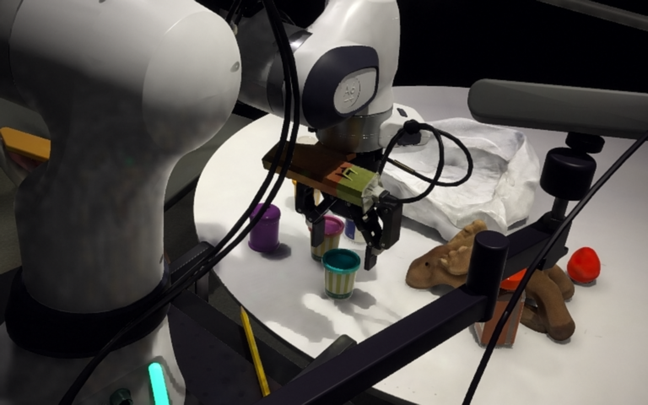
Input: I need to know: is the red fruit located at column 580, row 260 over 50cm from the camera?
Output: yep
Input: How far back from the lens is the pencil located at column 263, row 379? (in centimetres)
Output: 78.5cm
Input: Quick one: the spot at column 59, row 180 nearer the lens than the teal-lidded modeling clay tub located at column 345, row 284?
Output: yep
